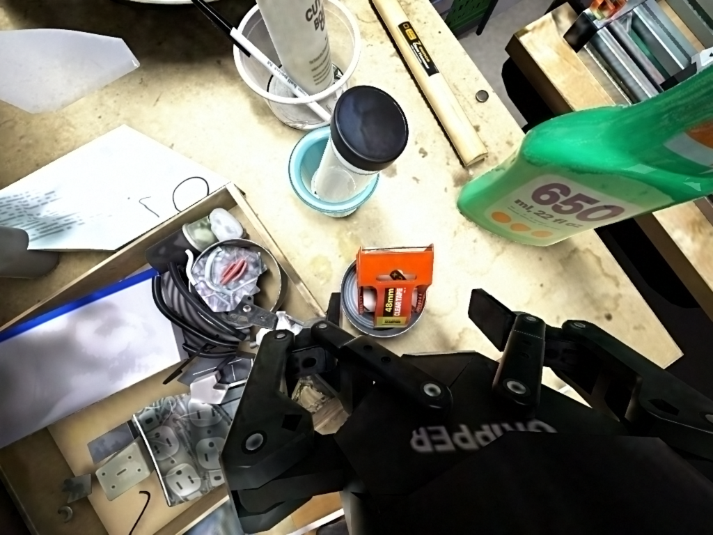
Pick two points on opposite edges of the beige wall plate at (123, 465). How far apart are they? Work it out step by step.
True size ≈ 5.3 cm
Edges: (105, 433), (134, 485)
Size in the image = √((134 - 105)² + (485 - 433)²) = 60 px
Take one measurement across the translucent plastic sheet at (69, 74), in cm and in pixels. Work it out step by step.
True size ≈ 8.1 cm
Edges: (69, 30), (69, 105)
Size in the image = 105 - 30 = 75 px
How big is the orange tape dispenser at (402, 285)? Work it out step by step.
True size ≈ 6.0 cm
Edges: (357, 287), (431, 284)
Size in the image = √((431 - 357)² + (287 - 284)²) = 74 px
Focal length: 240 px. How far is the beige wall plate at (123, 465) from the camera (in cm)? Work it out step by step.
Distance = focal length · true size / size in the image = 240 · 5.3 / 60 = 21.2 cm
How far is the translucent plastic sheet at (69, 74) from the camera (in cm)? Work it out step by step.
Distance = focal length · true size / size in the image = 240 · 8.1 / 75 = 25.9 cm
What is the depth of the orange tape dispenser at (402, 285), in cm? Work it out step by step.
Distance = focal length · true size / size in the image = 240 · 6.0 / 74 = 19.5 cm
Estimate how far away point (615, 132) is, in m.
0.14
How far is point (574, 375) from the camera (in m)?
0.11
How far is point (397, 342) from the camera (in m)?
0.26
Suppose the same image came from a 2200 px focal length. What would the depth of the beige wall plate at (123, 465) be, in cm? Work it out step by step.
Distance = focal length · true size / size in the image = 2200 · 5.3 / 60 = 194.3 cm
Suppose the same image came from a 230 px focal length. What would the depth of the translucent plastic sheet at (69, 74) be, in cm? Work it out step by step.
Distance = focal length · true size / size in the image = 230 · 8.1 / 75 = 24.8 cm
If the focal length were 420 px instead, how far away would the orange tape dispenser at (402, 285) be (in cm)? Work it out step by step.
Distance = focal length · true size / size in the image = 420 · 6.0 / 74 = 34.1 cm
